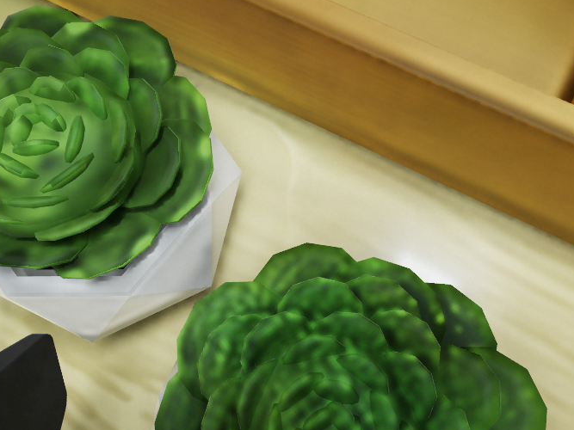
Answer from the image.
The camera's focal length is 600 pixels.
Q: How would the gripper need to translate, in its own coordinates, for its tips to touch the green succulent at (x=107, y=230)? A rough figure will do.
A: left: 5 centimeters, up: 0 centimeters and forward: 4 centimeters
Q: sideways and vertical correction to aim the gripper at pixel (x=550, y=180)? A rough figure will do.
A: right: 5 centimeters and up: 0 centimeters
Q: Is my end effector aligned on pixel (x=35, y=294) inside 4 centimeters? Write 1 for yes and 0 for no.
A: 0
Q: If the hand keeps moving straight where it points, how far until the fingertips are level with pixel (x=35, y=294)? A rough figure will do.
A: 3 centimeters
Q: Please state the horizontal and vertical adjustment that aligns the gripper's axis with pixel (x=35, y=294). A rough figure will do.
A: left: 6 centimeters and down: 1 centimeter
